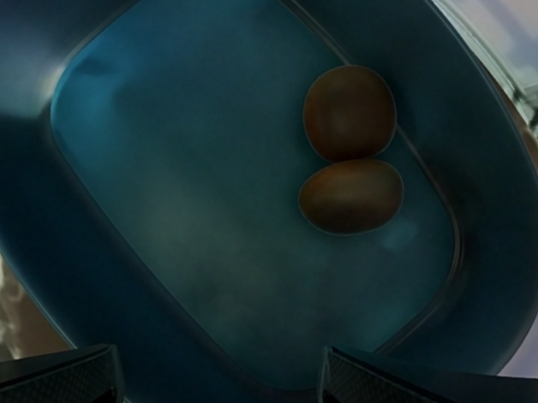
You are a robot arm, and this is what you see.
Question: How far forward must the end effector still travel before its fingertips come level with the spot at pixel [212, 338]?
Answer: Around 67 millimetres.

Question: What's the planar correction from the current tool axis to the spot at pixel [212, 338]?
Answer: Left by 7 millimetres and down by 27 millimetres.

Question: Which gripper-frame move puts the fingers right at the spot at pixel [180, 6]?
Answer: Left by 23 millimetres, up by 131 millimetres and forward by 69 millimetres.

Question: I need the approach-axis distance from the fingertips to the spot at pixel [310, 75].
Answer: Around 66 millimetres.

